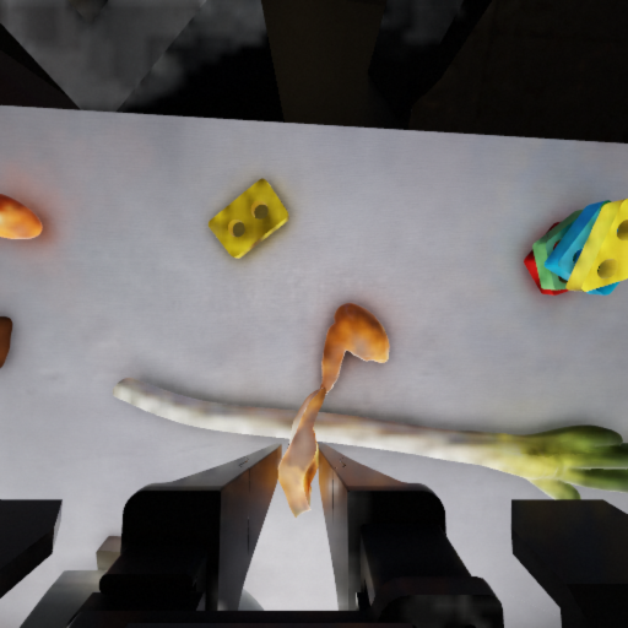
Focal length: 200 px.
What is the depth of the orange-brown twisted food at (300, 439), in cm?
11.7
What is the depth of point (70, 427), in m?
0.179
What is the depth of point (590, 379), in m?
0.171
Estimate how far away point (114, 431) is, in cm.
18.0
